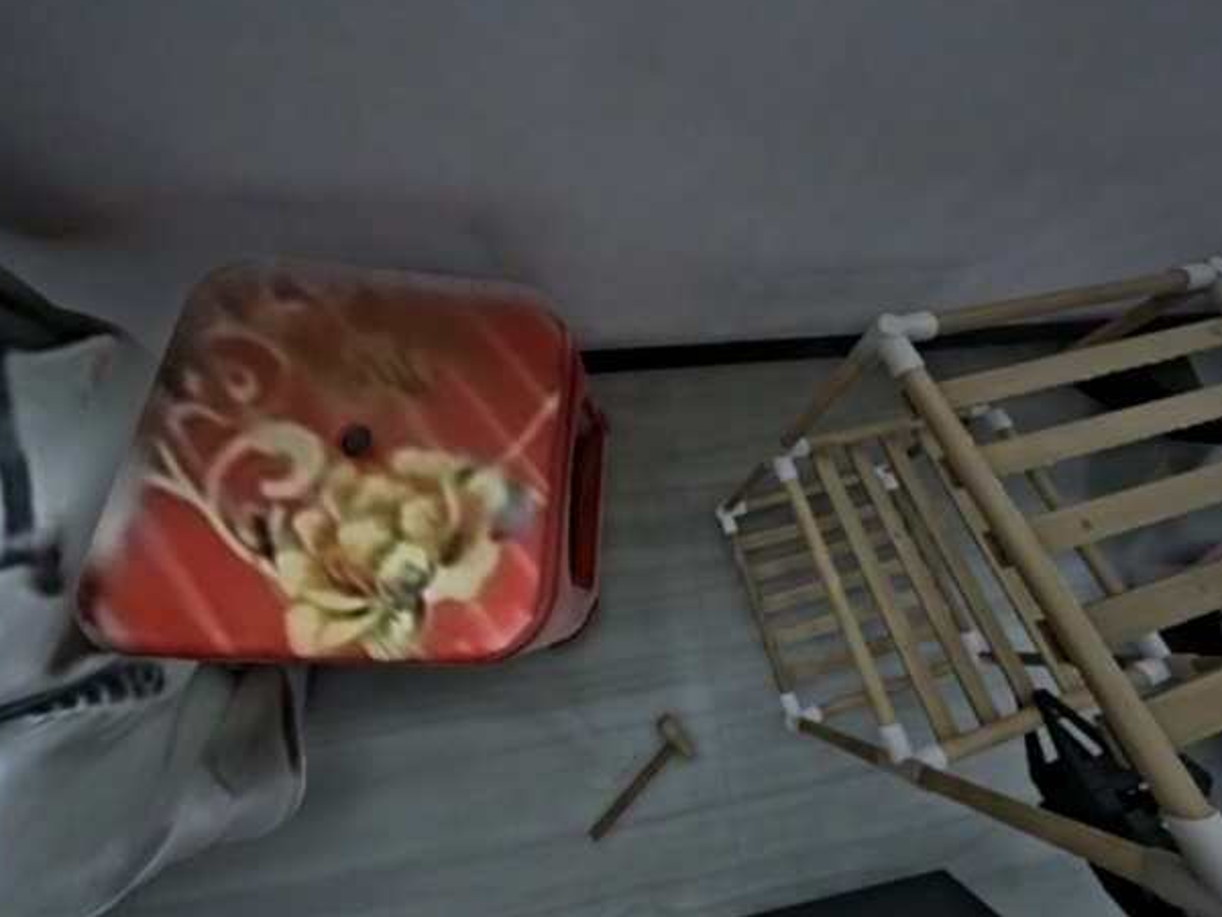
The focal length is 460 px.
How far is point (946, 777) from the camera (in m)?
0.381
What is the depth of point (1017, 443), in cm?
32.2
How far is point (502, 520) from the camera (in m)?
0.343
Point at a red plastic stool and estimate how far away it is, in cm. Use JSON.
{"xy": [426, 543], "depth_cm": 33.3}
